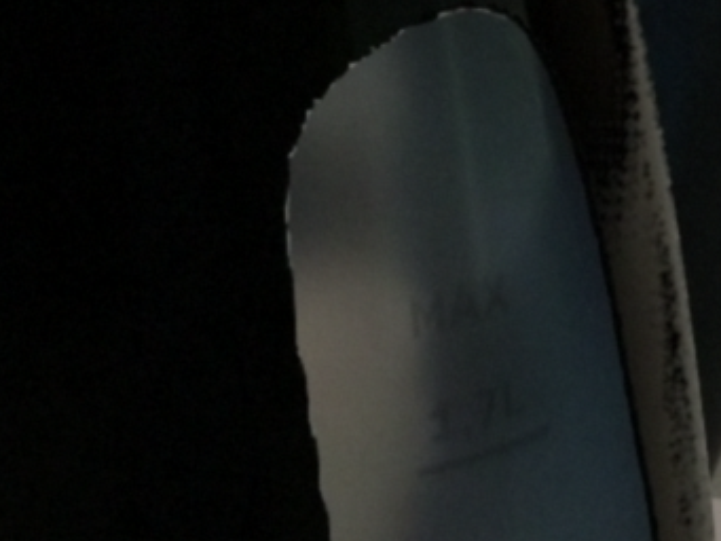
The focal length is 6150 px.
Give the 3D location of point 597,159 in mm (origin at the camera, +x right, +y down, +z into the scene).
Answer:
(19, -9, 499)

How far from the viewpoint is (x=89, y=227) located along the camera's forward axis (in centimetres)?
46.5

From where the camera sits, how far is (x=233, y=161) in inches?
18.44

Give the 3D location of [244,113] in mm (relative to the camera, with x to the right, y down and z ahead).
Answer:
(-9, -12, 468)

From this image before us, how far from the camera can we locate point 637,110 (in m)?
0.510

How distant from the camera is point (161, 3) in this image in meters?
0.463

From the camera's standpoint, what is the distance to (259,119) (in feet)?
1.537

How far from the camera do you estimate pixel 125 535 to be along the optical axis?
473 millimetres

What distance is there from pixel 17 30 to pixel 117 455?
0.035 m

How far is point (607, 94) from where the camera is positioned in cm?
50.2

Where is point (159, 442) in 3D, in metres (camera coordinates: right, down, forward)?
(-0.015, 0.013, 0.471)

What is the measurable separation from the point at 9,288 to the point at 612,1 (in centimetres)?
6.6

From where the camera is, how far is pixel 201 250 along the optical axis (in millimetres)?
469

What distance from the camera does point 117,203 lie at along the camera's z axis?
1.526 ft

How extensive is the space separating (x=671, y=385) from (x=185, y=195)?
0.066 metres

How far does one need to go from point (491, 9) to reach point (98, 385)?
4.5 cm
